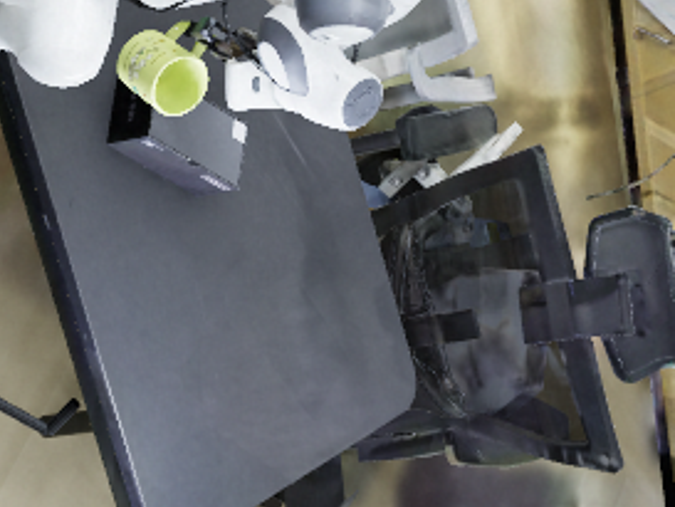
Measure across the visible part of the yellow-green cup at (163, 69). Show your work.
Real size ≈ 11.9 cm
Edge pixels: (154, 29), (174, 116)
Apparent size = sqrt((174 - 154)^2 + (116 - 29)^2) = 89 px
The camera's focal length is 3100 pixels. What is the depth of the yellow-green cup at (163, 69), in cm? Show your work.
Distance from the camera = focal length * real size / apparent size = 3100 * 11.9 / 89 = 414.5 cm
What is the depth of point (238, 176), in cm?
432.5
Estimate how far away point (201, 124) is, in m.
4.28
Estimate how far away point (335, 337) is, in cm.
457.4
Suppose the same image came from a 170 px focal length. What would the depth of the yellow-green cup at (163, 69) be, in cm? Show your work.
Distance from the camera = focal length * real size / apparent size = 170 * 11.9 / 89 = 22.7 cm
